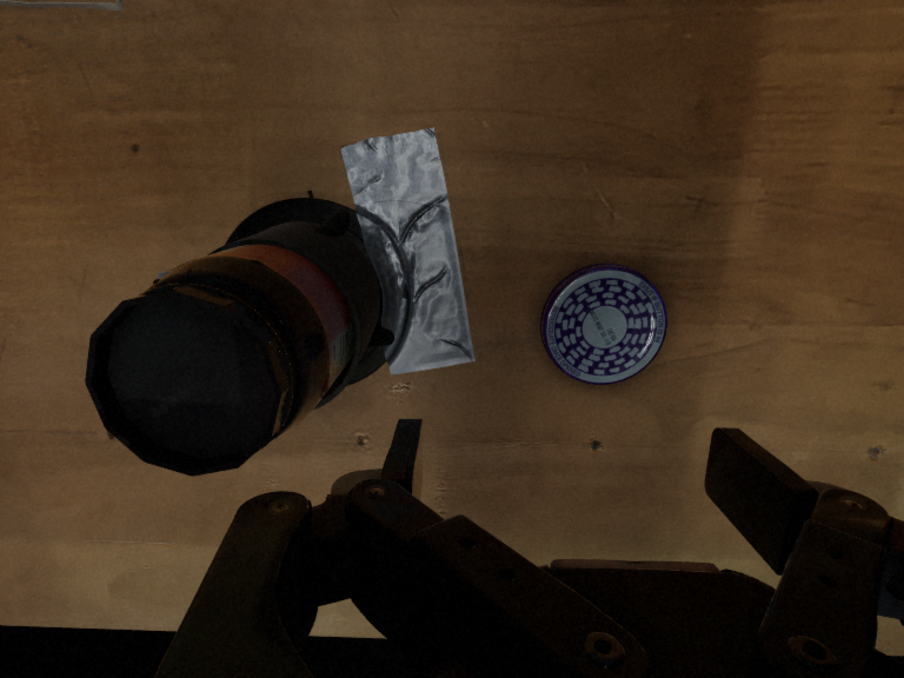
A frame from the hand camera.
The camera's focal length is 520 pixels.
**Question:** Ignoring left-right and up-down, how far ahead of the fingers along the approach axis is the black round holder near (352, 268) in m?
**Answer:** 0.08

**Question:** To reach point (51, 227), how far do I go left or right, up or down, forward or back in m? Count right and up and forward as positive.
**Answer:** -0.25, 0.06, 0.13

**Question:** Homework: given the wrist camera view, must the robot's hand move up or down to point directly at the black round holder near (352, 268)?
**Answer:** up

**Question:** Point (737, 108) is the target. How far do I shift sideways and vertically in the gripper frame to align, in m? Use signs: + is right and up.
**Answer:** 0.10, 0.11

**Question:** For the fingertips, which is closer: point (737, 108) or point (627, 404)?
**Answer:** point (627, 404)

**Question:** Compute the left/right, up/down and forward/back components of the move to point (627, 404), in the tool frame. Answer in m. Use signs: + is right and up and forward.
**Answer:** 0.07, -0.04, 0.12

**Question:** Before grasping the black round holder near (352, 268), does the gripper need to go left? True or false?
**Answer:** True.

